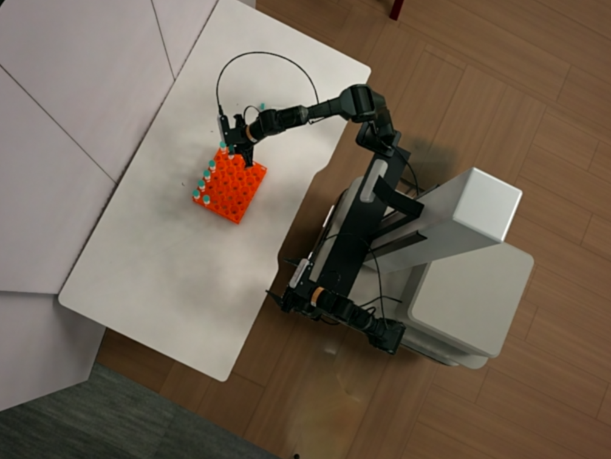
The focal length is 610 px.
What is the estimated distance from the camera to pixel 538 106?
3.089m

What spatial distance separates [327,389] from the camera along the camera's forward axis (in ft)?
9.052

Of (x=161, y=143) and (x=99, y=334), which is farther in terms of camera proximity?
(x=99, y=334)

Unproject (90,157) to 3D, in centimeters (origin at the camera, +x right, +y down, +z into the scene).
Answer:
(-60.5, -20.4, 172.7)

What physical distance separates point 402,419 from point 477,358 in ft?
2.114

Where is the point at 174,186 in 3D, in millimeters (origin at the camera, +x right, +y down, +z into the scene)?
(-437, -142, 2045)

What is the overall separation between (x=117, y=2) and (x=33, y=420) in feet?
6.260

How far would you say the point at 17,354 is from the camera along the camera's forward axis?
1.822 metres

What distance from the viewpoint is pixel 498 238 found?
1334mm

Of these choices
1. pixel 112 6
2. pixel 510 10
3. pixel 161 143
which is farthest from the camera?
pixel 510 10

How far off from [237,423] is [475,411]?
1.093 meters

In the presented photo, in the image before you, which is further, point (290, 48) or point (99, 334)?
point (99, 334)

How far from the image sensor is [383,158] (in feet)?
6.946

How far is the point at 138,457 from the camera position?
8.597 feet

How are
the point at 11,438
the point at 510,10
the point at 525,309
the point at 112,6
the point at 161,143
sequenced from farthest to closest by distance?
1. the point at 510,10
2. the point at 525,309
3. the point at 11,438
4. the point at 161,143
5. the point at 112,6

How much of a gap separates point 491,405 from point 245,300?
1.467 metres

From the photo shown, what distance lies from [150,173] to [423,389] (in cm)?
160.1

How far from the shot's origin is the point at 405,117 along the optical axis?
117.62 inches

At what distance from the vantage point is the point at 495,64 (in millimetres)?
3090

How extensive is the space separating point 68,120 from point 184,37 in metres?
0.656

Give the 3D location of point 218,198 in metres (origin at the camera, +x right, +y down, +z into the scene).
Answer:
(-0.291, -0.104, 2.050)

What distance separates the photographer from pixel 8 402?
6.109ft

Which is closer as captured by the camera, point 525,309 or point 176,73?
point 176,73
